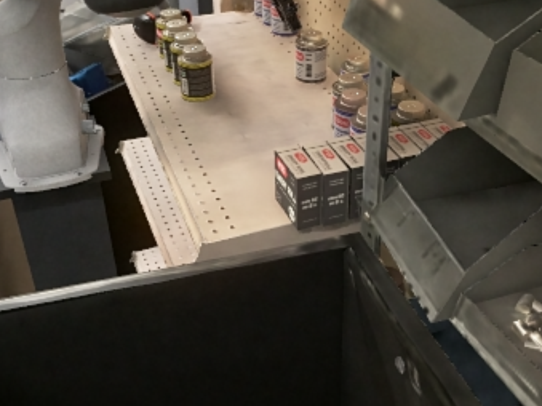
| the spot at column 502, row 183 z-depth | 98.9 centimeters. |
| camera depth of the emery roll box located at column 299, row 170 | 98.0 centimeters. |
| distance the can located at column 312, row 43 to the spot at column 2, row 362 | 81.1 centimeters. |
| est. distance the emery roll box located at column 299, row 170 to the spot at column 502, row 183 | 29.1 centimeters. |
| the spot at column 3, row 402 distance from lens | 92.0 centimeters. |
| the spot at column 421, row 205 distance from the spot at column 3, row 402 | 58.9 centimeters. |
